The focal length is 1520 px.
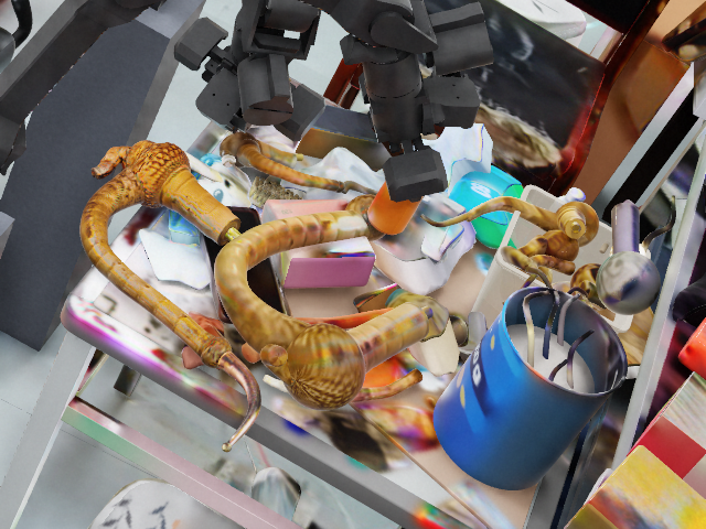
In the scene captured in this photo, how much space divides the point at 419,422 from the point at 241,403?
0.696ft

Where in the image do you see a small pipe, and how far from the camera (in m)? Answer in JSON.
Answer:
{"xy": [571, 220], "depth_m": 1.805}

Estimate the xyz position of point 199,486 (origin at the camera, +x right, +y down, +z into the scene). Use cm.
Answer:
(-17.4, 25.2, 171.7)

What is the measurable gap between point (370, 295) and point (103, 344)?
12.50 inches

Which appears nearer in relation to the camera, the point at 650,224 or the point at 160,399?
the point at 650,224

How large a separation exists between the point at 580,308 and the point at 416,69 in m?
0.331

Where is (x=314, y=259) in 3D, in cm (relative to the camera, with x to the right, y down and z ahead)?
(-4.3, -0.6, 171.1)

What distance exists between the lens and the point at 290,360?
1.571m

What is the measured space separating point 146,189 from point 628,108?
147.0cm

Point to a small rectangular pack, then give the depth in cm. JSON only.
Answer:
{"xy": [331, 270], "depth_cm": 172.9}

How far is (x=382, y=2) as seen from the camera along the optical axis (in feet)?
4.754

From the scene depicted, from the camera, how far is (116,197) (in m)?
1.688

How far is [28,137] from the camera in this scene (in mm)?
2161

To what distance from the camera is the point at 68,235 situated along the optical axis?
2.245 metres

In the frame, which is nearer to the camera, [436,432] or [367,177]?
[436,432]

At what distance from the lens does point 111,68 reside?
6.721ft

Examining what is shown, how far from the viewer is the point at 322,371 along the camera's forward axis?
1.553 meters

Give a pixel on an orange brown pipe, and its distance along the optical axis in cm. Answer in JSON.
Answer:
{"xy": [157, 176], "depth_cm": 169.7}

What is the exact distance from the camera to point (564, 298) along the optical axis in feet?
5.441

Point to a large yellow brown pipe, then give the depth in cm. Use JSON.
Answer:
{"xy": [311, 377], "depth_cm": 155.6}
